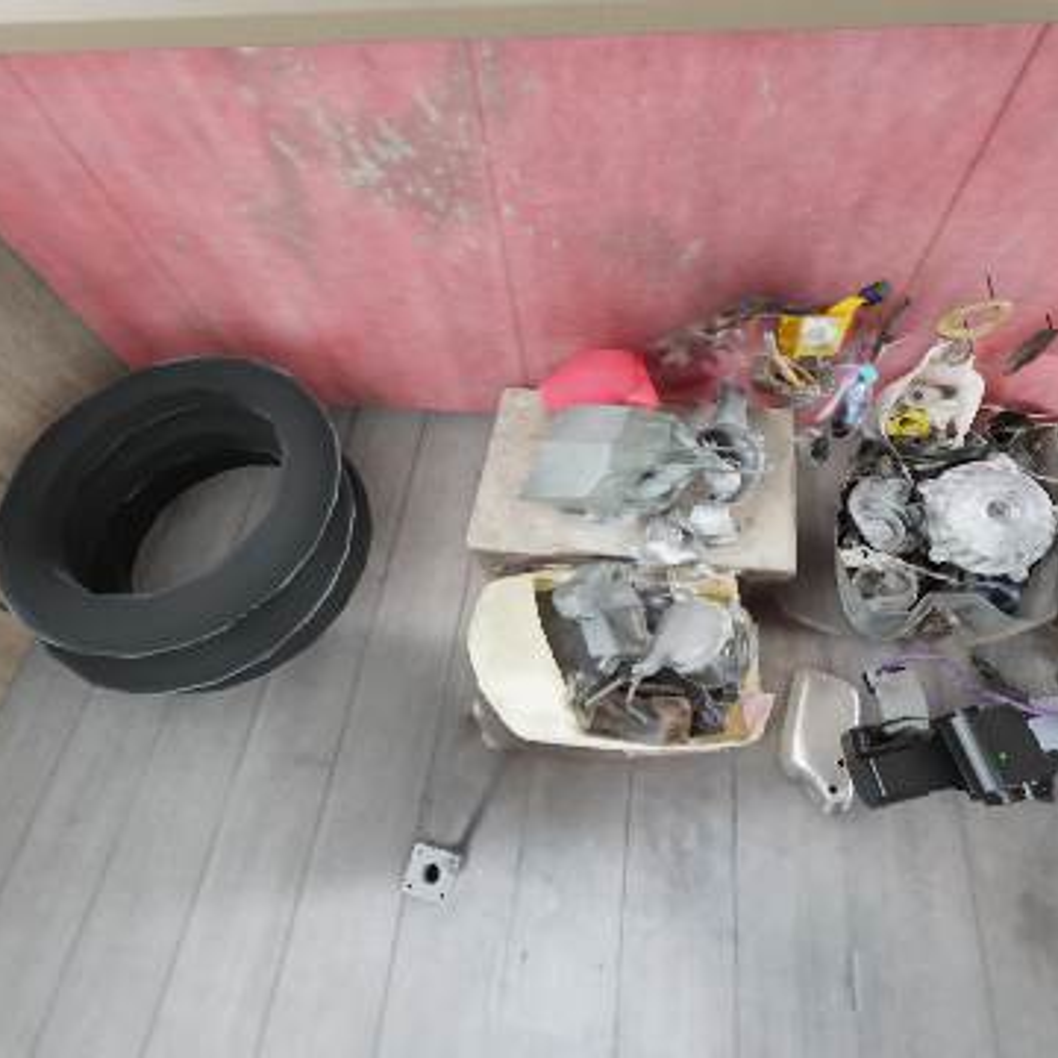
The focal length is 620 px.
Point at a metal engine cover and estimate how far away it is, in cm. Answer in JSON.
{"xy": [818, 736], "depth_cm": 93.3}
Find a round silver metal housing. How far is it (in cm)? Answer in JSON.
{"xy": [1012, 506], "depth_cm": 94.7}
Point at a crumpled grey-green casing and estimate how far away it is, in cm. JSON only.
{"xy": [653, 448], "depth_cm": 94.4}
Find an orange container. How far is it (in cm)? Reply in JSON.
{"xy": [818, 330], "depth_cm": 95.7}
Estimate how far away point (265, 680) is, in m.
1.084
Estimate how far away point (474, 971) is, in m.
0.863
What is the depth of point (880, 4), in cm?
59.9
